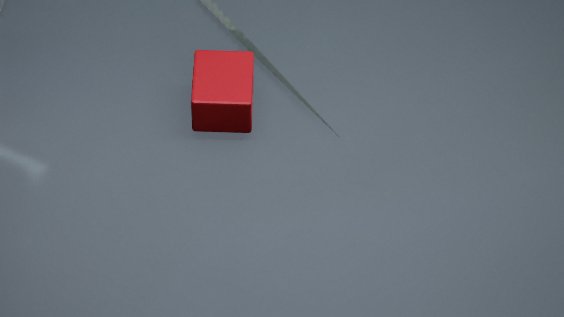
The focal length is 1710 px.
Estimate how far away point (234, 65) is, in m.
0.682
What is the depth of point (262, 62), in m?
0.710
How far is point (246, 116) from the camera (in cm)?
67.8
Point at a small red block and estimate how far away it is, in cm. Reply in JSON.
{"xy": [217, 72], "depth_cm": 68.0}
